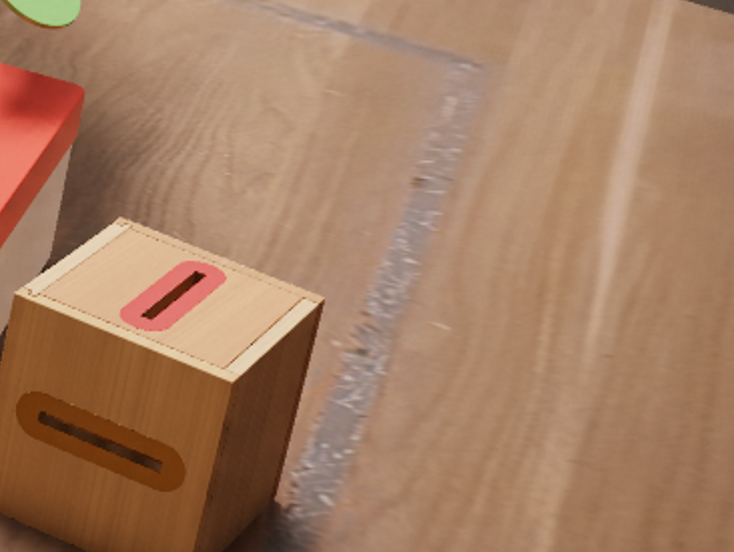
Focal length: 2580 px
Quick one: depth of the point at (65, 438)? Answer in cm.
90.1 centimeters.
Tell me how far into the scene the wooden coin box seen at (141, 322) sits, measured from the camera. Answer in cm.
89.0 centimeters.
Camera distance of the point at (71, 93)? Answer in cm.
106.5 centimeters.
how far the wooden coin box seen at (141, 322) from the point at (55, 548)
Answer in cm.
9.0 centimeters.
